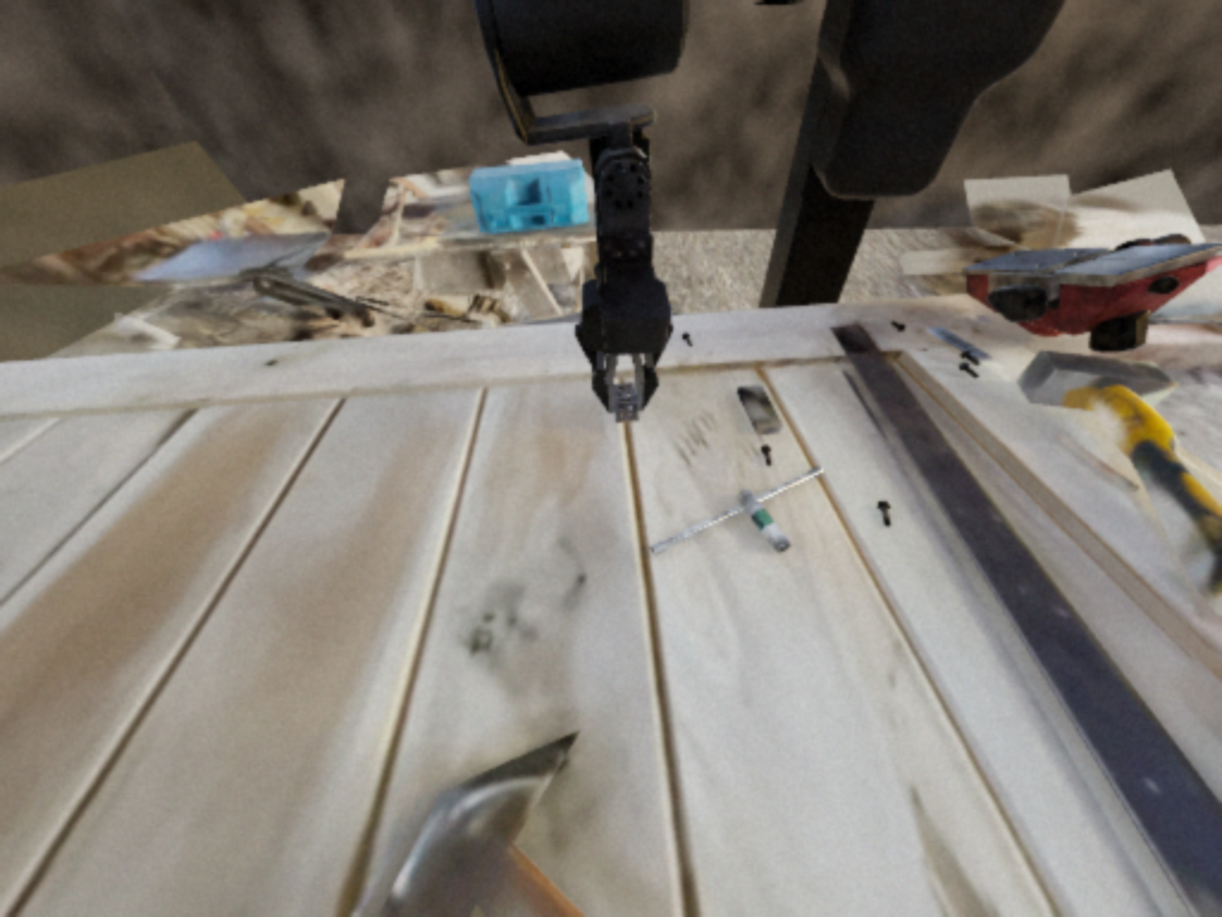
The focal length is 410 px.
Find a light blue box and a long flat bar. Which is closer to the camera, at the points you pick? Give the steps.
Light blue box: at (507, 199), depth ≈ 154.1 cm
Long flat bar: at (1182, 825), depth ≈ 22.2 cm
Comparison: 22.2 < 154.1
Closer to the camera: long flat bar
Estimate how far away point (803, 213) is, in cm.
87.4
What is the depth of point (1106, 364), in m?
0.438
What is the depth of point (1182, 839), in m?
0.218
